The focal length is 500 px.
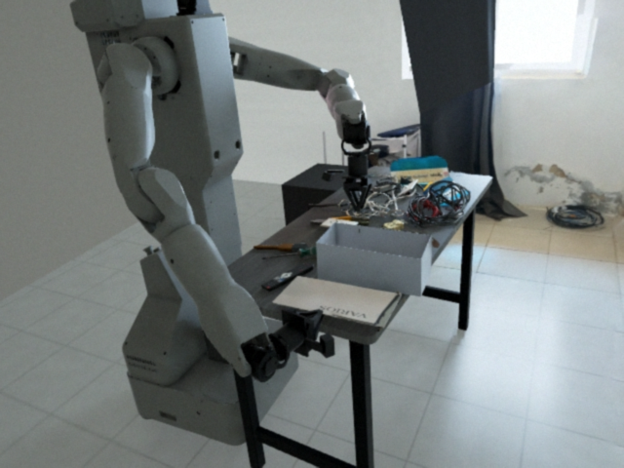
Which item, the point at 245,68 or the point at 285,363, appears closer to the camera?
the point at 285,363

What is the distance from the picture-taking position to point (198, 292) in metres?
1.016

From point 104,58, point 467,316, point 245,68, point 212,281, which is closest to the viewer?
point 212,281

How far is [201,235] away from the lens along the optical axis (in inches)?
41.45

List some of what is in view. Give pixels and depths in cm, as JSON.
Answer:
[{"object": "black cable coil", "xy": [439, 196], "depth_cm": 178.6}, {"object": "wide brush", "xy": [298, 246], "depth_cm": 159.7}, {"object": "black remote control", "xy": [275, 282], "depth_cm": 139.6}]

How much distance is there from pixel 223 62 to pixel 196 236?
2.209ft

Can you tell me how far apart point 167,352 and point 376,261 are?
2.900 feet

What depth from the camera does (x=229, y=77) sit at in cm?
151.2

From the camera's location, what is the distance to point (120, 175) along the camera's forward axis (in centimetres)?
108.8

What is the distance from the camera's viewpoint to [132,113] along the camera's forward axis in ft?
3.752

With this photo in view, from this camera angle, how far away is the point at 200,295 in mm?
1016

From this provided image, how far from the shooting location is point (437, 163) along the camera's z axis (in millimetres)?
2146

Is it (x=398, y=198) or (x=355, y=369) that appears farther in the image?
(x=398, y=198)

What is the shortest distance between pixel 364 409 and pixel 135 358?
2.953 ft

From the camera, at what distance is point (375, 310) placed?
3.784 feet

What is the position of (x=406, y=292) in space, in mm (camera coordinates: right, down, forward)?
(247, 155, 1302)

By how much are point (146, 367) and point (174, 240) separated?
3.026 ft

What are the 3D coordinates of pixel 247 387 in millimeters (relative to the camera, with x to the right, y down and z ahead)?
(-206, 487, 1575)
